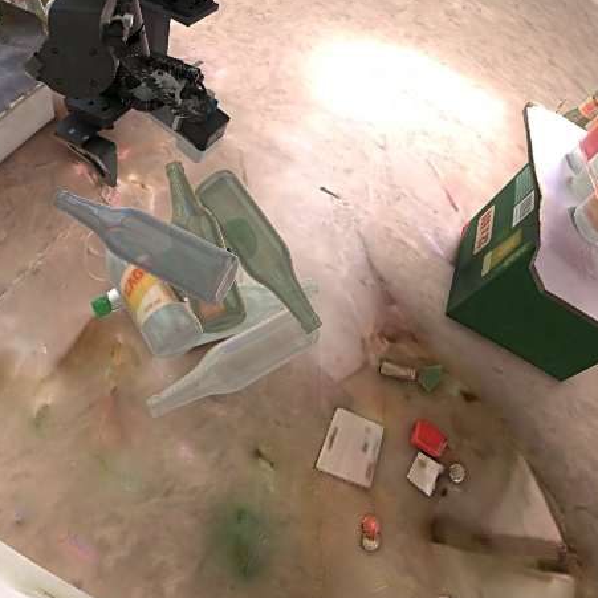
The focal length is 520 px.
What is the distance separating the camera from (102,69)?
311mm

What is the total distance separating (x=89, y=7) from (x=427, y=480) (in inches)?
30.06

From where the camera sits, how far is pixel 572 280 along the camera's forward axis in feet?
2.226

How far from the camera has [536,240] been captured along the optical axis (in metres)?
0.701

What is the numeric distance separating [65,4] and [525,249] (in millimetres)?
679

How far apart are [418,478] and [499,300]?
12.64 inches

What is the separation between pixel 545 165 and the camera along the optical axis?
0.782 m

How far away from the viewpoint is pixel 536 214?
72.5cm

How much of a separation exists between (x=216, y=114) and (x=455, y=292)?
64.6 cm

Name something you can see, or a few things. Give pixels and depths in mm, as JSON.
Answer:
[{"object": "translucent bottle", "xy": [141, 231], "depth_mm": 612}]

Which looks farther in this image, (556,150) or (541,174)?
(556,150)

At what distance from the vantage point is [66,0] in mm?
278

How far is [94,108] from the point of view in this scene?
15.88 inches

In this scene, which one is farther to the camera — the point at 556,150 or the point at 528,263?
the point at 556,150

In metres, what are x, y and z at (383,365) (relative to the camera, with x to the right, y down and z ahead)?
(0.140, 0.107, 0.836)

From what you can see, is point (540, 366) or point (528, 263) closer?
point (528, 263)

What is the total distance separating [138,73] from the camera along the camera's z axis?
27.7cm

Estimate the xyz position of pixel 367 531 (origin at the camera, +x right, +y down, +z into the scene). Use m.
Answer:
(0.110, 0.340, 0.712)
